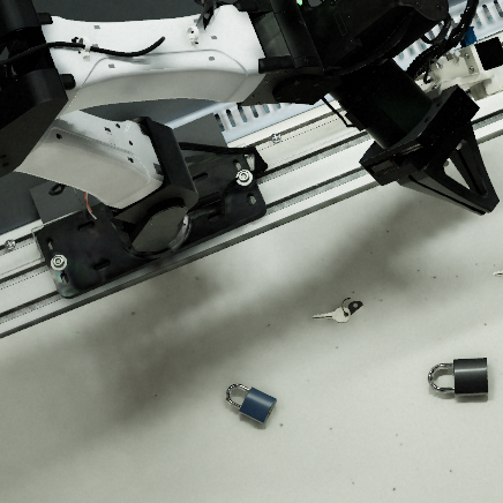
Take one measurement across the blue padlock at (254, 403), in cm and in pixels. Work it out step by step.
Physical size ≈ 4.4 cm
Endpoints: (226, 390), (271, 412)
Apparent size = √((271 − 226)² + (412 − 390)²) = 50 px
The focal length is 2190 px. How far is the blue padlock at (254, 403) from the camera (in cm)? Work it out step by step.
Distance from the camera = focal length × physical size ÷ apparent size = 2190 × 4.4 ÷ 50 = 192.7 cm
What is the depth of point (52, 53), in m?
1.570
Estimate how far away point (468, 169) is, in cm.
182.4
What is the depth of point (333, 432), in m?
1.894
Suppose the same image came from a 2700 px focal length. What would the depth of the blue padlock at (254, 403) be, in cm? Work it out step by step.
Distance from the camera = focal length × physical size ÷ apparent size = 2700 × 4.4 ÷ 50 = 237.6 cm
